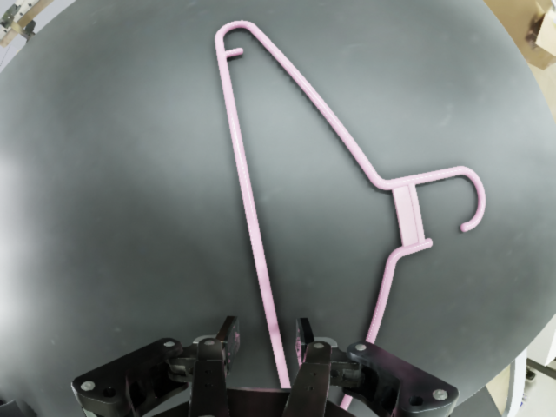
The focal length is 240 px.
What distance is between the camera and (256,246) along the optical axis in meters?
0.156

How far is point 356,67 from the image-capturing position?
0.170 meters

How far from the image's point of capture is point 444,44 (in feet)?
0.565

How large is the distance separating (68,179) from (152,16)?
0.190 metres

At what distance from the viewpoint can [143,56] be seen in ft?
0.573

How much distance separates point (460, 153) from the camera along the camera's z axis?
16.5 centimetres

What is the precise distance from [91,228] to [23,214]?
0.433 feet

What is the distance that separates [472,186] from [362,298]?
0.447 feet

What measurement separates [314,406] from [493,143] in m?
0.259

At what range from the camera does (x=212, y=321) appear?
0.160 meters

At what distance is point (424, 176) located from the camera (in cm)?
15.6

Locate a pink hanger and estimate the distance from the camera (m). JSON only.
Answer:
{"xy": [407, 223], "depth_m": 0.157}

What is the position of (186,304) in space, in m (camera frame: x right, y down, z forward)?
(-0.068, 0.071, 0.161)

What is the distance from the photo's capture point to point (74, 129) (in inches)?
6.76

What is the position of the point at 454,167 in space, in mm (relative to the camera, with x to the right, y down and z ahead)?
(143, -33, 159)
